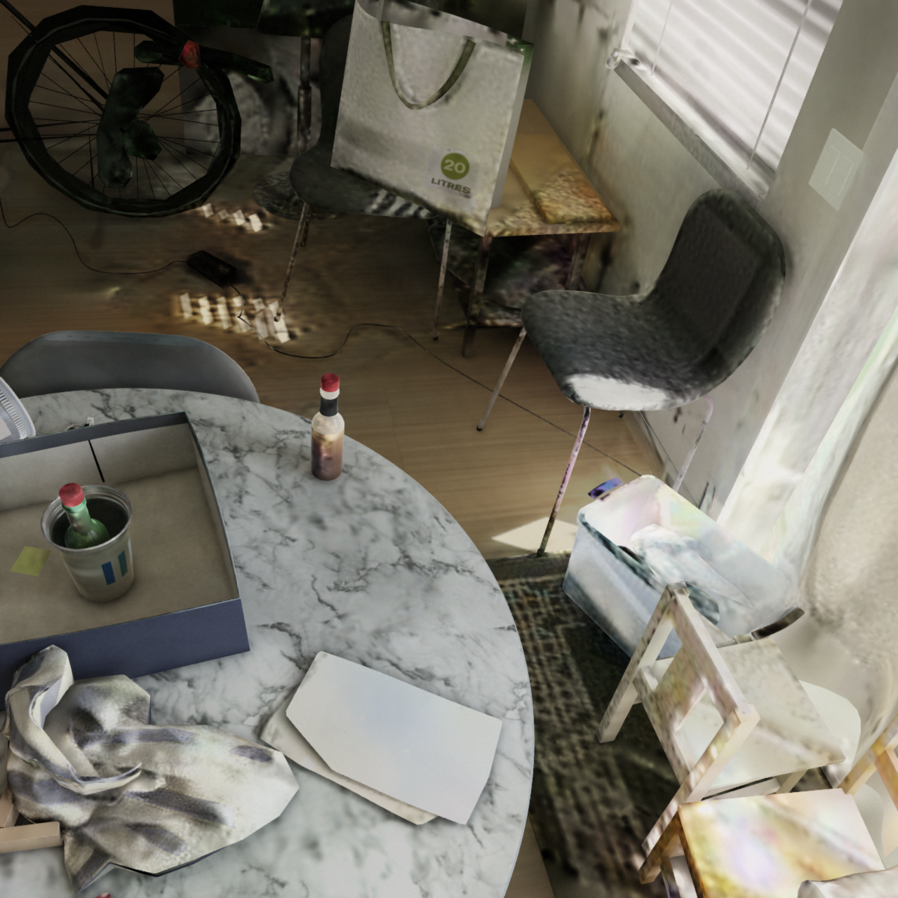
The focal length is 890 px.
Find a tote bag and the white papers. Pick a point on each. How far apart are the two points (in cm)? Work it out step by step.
Tote bag: pixel (443, 152), depth ~ 235.7 cm
White papers: pixel (367, 718), depth ~ 100.9 cm
Difference across the image ~ 109.6 cm
Depth difference = 235.7 - 100.9 = 134.8 cm
Distance = sqrt(difference across the image**2 + depth difference**2) = sqrt(109.6**2 + 134.8**2) = 173.7 cm
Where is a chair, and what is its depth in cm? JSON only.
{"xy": [591, 358], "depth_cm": 207.3}
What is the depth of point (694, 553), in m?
2.082
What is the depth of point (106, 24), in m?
2.657
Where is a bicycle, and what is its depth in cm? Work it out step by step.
Pixel: (125, 85)
Edge pixels: (4, 103), (241, 121)
Span in the image = sqrt((241 - 4)**2 + (121 - 103)**2) = 238 px
Physical span ~ 71.9 cm
Distance from the camera = focal length * physical span / span in the image = 890 * 71.9 / 238 = 268.9 cm
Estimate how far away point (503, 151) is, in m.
2.291
